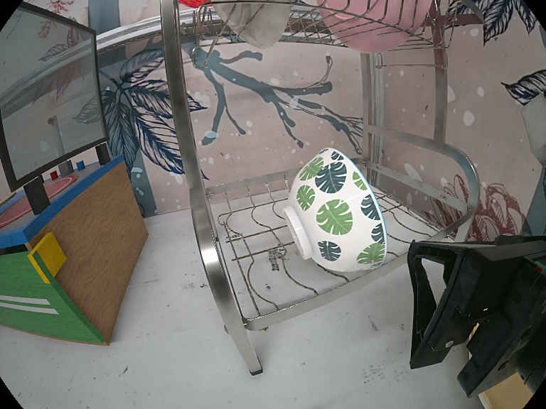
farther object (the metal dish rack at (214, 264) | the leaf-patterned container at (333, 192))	leaf-patterned container
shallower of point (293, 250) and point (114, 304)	point (114, 304)
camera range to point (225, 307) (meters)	0.111
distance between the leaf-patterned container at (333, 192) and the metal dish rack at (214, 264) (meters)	0.093
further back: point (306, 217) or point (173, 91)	point (306, 217)
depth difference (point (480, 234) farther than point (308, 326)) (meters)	0.077
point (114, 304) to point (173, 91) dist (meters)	0.260
